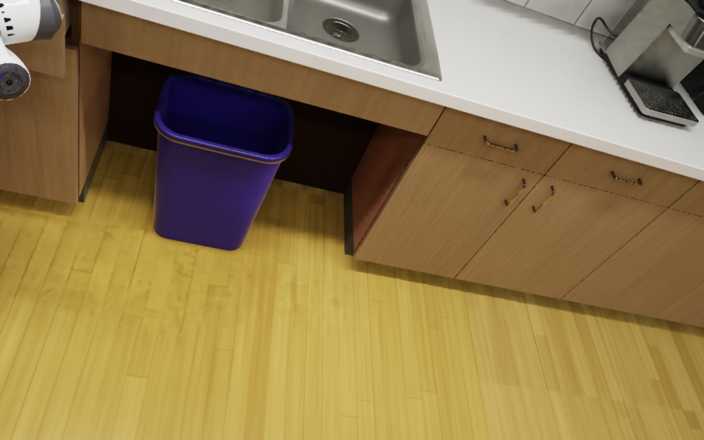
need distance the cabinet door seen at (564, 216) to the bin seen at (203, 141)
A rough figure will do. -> Roughly 117 centimetres.
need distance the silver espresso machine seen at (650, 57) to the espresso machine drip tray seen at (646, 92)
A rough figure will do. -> Roughly 11 centimetres.
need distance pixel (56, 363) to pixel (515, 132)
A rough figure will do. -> Roughly 141 centimetres.
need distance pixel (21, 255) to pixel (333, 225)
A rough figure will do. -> Roughly 105 centimetres.
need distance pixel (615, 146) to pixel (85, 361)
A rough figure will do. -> Roughly 159 centimetres.
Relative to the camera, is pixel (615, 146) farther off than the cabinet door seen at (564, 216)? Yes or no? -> No.
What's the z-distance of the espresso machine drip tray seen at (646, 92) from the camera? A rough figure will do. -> Roughly 177 centimetres.
